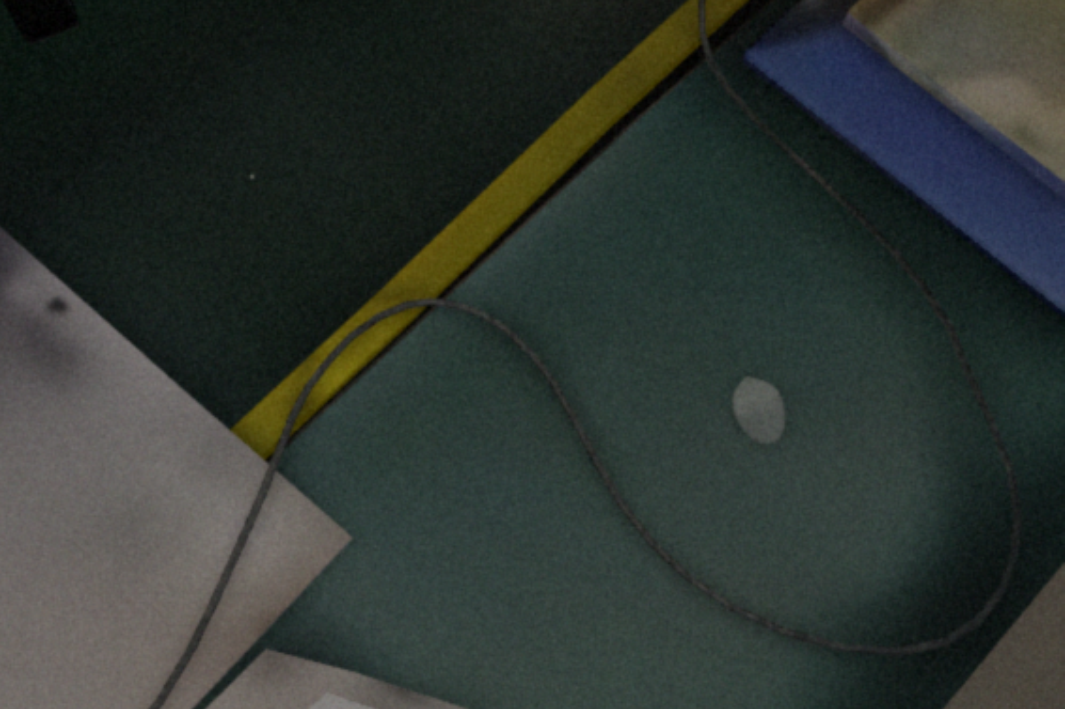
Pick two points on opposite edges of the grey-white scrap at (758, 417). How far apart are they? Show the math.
Physical span ≈ 4.0 cm
Opposite edges: (758, 378), (758, 441)
Span in the image = 441 − 378 = 63 px
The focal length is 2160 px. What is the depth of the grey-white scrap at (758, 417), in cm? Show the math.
Depth = focal length × physical span ÷ span in the image = 2160 × 4.0 ÷ 63 = 137.1 cm
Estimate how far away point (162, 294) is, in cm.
132.1
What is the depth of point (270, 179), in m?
1.361
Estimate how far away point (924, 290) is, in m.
1.327
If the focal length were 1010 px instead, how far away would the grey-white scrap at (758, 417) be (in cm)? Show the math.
Depth = focal length × physical span ÷ span in the image = 1010 × 4.0 ÷ 63 = 64.1 cm
